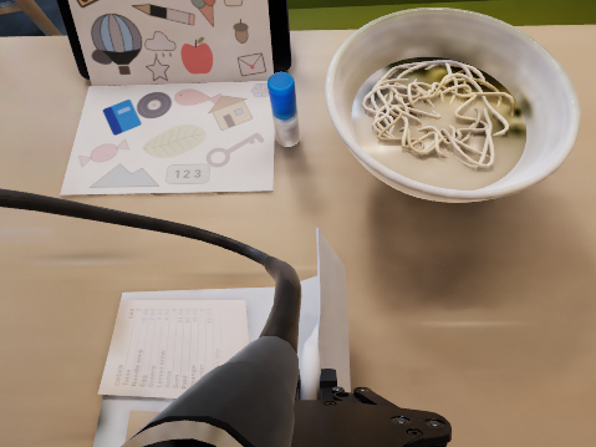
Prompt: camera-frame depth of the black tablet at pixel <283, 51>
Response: Roughly 42.9 cm.

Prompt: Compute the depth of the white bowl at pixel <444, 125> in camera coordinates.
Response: Roughly 31.5 cm.

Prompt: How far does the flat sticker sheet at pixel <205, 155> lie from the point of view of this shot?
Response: Roughly 39.4 cm.

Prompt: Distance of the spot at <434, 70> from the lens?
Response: Roughly 34.4 cm.

